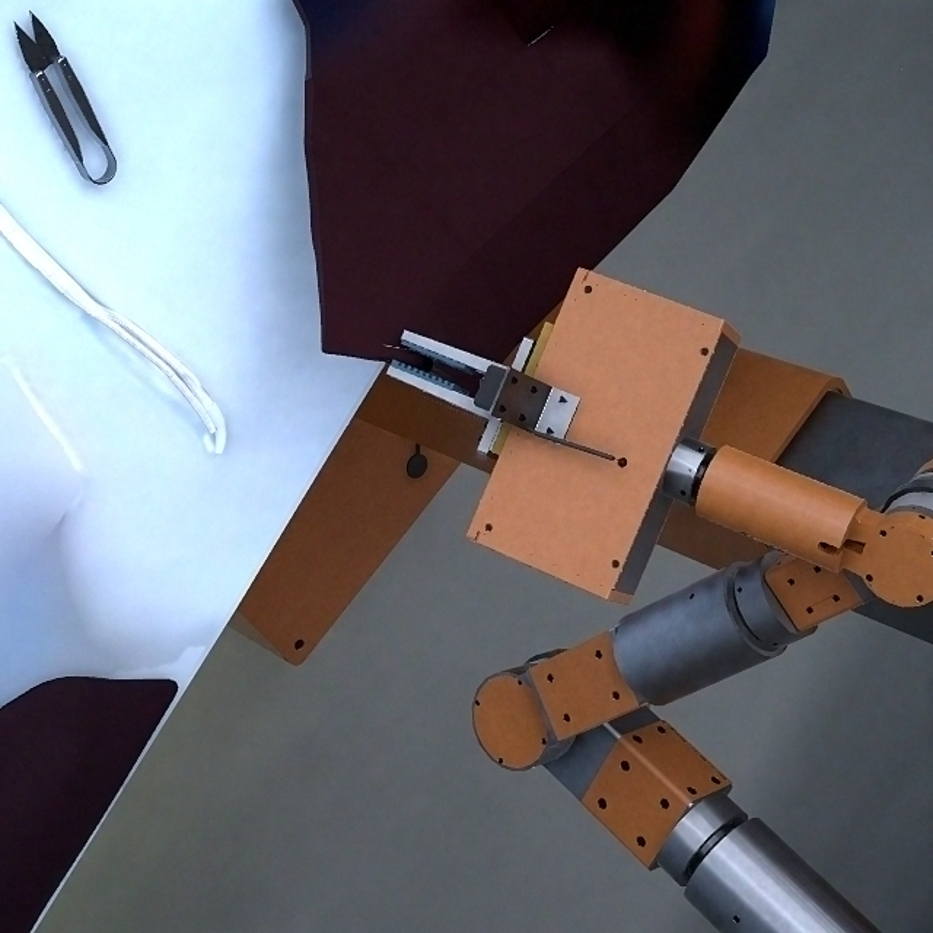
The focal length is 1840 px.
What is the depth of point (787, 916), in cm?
105.5
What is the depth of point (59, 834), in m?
1.152
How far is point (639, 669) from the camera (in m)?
1.048
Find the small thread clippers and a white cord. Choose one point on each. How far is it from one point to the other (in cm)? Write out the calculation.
Small thread clippers: pixel (45, 91), depth ≈ 101.2 cm
White cord: pixel (10, 233), depth ≈ 102.6 cm
Difference across the image ≈ 8.0 cm
Depth difference = 102.6 − 101.2 = 1.4 cm
Total distance = √(difference across the image² + depth difference²) = √(8.0² + 1.4²) = 8.1 cm
